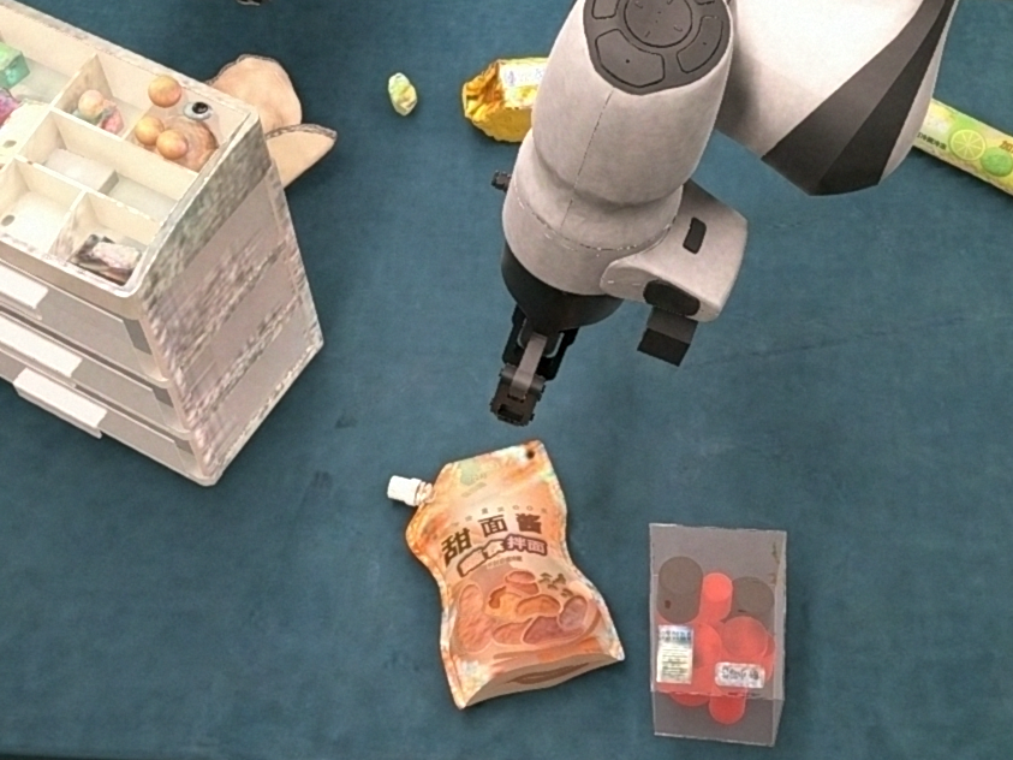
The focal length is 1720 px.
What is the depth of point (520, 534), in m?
1.117
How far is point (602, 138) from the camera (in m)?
0.808
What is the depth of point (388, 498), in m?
1.167
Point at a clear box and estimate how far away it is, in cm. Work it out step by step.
Location: (739, 615)
Edge pixels: (717, 527), (717, 740)
Apparent size = 740 − 527 = 213 px
Real size ≈ 13.1 cm
Depth = focal length × real size / apparent size = 1720 × 13.1 / 213 = 105.8 cm
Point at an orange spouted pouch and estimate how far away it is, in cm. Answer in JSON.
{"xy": [517, 524], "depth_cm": 112.1}
